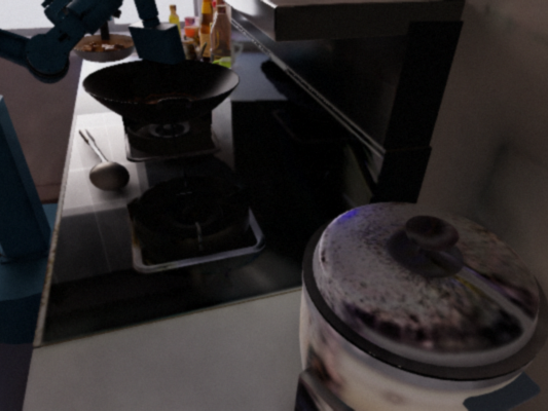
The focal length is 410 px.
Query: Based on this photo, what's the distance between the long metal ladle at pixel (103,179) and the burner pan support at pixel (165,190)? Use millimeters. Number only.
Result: 154
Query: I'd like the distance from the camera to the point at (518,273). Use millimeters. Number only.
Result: 428
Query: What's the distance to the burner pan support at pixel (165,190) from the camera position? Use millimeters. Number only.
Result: 907
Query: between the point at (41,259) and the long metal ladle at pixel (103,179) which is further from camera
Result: point at (41,259)
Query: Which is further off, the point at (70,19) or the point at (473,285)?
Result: point at (70,19)
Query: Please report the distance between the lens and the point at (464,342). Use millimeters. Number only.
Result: 359
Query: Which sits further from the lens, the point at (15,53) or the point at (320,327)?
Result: point at (15,53)
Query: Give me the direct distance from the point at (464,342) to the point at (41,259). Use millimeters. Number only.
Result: 1512
